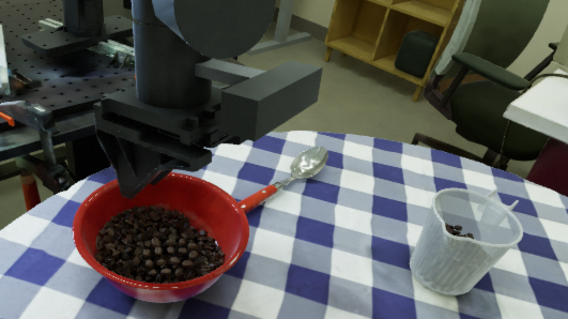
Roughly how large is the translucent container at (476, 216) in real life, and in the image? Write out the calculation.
Physical size ≈ 10.9 cm
Edge pixels: (449, 294), (485, 194)
Size in the image = √((485 - 449)² + (294 - 194)²) = 106 px
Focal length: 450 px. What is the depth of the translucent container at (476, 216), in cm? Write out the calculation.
Distance from the camera = focal length · physical size / size in the image = 450 · 10.9 / 106 = 46.3 cm
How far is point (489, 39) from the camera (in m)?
1.69
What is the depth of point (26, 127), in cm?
58.4
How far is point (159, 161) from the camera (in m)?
0.33
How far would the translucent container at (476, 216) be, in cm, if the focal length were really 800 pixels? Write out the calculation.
Distance from the camera = focal length · physical size / size in the image = 800 · 10.9 / 106 = 82.3 cm
